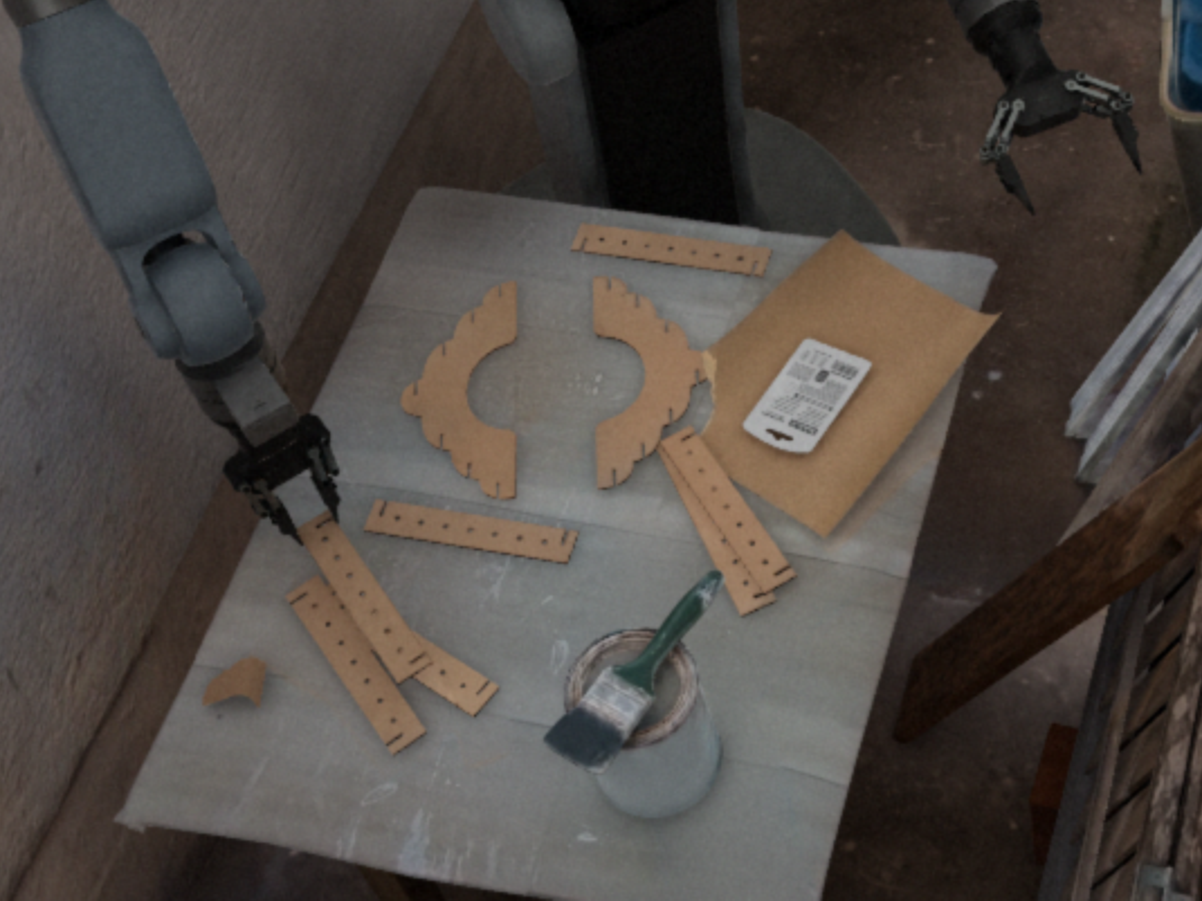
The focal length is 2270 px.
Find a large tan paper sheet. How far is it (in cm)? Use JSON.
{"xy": [852, 450], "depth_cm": 206.9}
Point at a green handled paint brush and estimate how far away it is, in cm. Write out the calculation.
Position in the image: (587, 724)
Endpoints: (568, 761), (716, 596)
Apparent size = sqrt((716 - 568)^2 + (761 - 596)^2) = 222 px
Physical size: about 17.9 cm
Distance from the camera = focal length * physical size / apparent size = 2270 * 17.9 / 222 = 183.0 cm
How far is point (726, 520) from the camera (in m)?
2.036
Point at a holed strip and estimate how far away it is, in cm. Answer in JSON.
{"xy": [356, 681], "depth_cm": 197.8}
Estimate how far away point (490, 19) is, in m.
2.294
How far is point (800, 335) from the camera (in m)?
2.158
